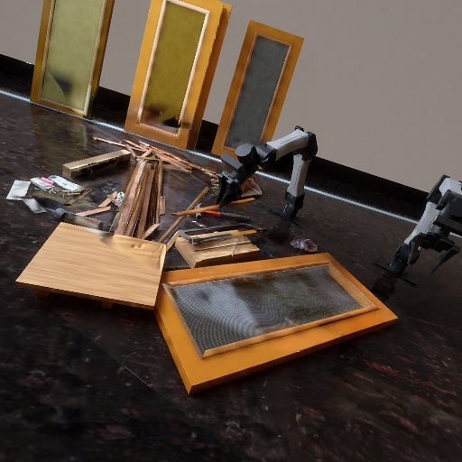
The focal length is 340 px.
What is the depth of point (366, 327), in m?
1.078
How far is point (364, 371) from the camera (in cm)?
96.3
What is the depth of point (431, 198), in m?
1.378
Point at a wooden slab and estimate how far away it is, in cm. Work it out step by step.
Location: (74, 268)
Edges: (35, 256), (159, 282)
Span in the image = √((159 − 35)² + (282 − 256)²) = 127 px
Actual span ≈ 33.0 cm
Depth = focal length × actual span ÷ span in the image = 340 × 33.0 ÷ 127 = 88.3 cm
